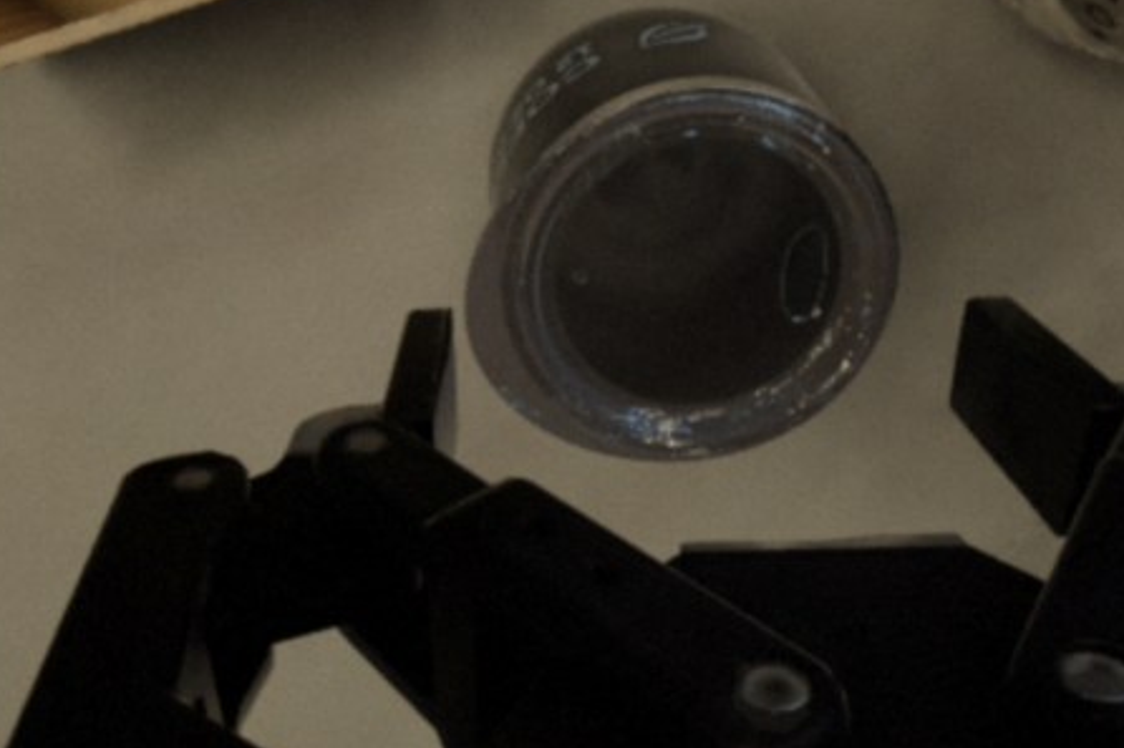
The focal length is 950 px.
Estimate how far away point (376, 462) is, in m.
0.109
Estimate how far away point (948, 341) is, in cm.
32.6
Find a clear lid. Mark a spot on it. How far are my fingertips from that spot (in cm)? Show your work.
Where the fingertips would meet: at (695, 323), depth ≈ 17.2 cm
Clear lid: at (646, 177), depth ≈ 18.2 cm
Ahead = object depth - fingertip depth = 18.2 - 17.2 = 1.0 cm
Right of the fingertips ≈ -0.8 cm
Down from the fingertips ≈ -2.7 cm
Distance = √(ahead² + right² + down²) = √(1.0² + (-0.8)² + (-2.7)²) = 3.0 cm
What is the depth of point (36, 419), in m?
0.324
